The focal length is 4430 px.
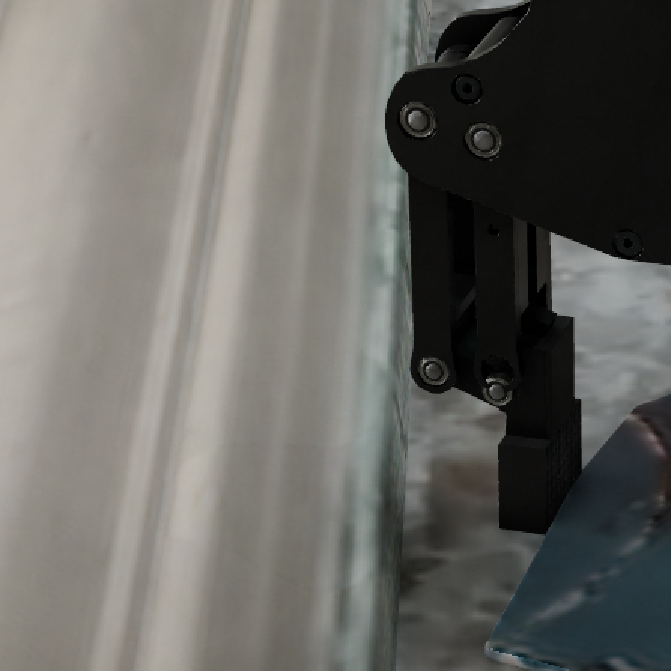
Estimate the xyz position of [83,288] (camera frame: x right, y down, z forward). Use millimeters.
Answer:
(-40, -7, 699)

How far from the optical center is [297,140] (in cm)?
77.8

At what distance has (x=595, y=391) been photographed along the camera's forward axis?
722 millimetres

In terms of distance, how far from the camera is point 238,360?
0.687 metres

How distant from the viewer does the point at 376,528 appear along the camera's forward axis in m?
0.653

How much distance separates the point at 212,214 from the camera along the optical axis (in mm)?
745

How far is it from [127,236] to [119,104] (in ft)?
0.181

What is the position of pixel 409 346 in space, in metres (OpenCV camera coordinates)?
(0.012, 0.002, 0.737)

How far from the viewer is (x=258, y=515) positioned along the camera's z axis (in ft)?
2.110

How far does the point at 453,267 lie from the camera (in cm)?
66.2

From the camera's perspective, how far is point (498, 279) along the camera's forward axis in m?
0.658

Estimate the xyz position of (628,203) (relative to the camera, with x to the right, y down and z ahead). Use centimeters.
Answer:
(4.2, -1.9, 64.1)

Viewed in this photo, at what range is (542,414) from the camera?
66.8cm
